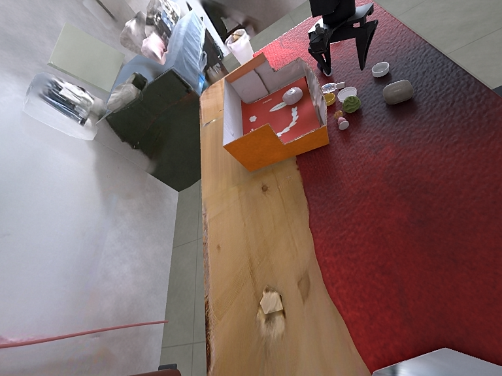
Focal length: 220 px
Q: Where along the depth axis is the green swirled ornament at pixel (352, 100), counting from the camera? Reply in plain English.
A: The depth is 48.9 cm.
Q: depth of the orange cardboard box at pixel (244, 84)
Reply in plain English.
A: Around 67.7 cm.
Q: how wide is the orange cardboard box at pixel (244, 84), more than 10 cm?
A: yes
